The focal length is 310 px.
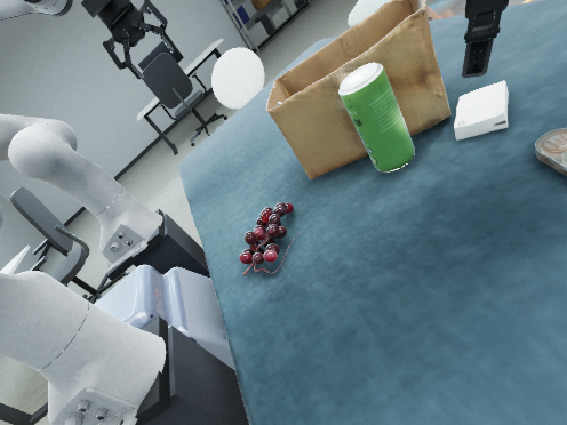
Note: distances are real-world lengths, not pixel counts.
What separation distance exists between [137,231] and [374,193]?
0.607m

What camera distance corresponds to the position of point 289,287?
0.445 meters

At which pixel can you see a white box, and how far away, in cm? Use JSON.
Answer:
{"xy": [490, 114], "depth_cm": 46.4}

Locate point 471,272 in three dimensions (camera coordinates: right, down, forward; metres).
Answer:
(0.176, 0.063, 0.341)

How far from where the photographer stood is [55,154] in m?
0.625

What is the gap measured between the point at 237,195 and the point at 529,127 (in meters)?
0.502

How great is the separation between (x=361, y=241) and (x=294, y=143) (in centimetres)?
22.4

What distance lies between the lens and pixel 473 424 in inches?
9.82

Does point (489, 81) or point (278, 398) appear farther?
point (489, 81)

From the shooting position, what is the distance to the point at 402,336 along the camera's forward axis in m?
0.323

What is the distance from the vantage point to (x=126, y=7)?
25.56 inches

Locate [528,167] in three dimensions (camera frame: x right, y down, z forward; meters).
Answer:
(0.253, -0.043, 0.403)

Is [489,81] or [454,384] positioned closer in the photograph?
[454,384]

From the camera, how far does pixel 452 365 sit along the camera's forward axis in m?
0.286

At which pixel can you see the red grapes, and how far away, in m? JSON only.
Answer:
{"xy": [262, 233], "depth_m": 0.508}

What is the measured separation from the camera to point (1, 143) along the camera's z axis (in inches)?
25.27

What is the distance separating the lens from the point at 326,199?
551mm

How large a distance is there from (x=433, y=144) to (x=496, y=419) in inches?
14.38

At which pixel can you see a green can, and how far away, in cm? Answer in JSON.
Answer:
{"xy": [378, 112], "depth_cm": 45.5}

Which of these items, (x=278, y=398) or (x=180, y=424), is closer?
(x=278, y=398)
